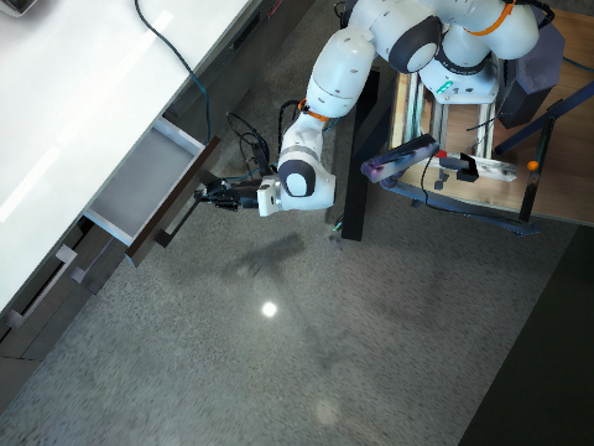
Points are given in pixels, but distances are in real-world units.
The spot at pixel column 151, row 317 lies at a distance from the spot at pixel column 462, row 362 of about 3.7 feet.
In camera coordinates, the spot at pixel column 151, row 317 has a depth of 7.6 feet.
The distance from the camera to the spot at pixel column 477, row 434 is 7.9 feet.
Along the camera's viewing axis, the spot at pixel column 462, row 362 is 8.1 feet out.
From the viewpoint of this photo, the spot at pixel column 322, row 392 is 7.7 feet away.
